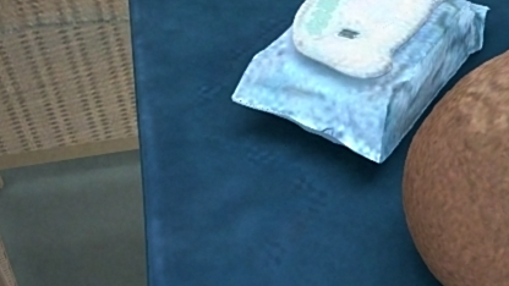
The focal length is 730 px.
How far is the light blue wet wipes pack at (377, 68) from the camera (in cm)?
47.5
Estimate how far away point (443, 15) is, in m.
0.477
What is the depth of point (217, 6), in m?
0.573
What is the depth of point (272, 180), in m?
0.445
